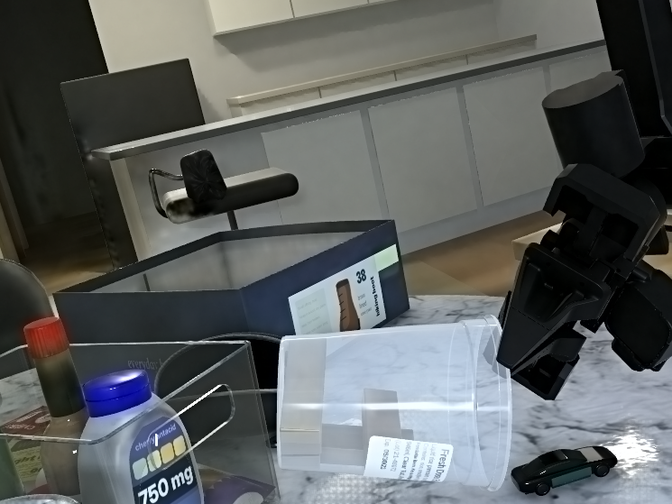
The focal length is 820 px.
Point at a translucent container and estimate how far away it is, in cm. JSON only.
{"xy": [448, 429], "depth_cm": 48.7}
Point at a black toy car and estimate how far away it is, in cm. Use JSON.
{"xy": [542, 471], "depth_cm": 54.8}
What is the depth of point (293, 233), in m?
1.090
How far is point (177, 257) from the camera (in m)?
1.094
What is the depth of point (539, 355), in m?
0.521
